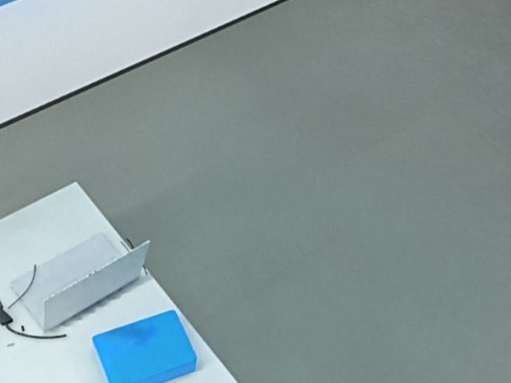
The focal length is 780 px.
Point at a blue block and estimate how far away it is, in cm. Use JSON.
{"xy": [139, 358], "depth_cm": 236.4}
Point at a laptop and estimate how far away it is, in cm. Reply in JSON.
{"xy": [79, 284], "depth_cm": 231.6}
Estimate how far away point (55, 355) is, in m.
2.453
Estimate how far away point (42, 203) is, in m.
2.793
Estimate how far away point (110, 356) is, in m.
2.367
